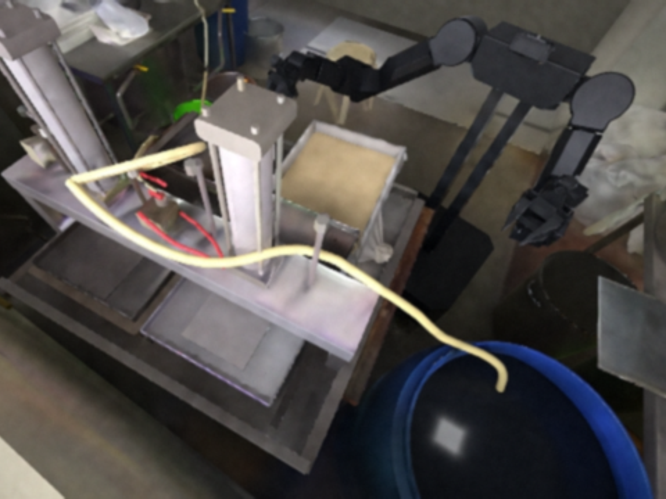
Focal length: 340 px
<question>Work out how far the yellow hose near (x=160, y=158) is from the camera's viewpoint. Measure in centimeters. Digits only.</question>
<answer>64.9</answer>
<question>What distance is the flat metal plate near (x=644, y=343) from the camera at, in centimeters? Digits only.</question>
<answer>105.4</answer>
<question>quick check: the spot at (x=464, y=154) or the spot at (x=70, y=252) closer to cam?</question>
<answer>spot at (x=70, y=252)</answer>
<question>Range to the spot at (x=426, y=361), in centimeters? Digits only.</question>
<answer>84.2</answer>
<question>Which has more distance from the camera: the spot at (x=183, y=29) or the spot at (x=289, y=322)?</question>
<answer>spot at (x=183, y=29)</answer>
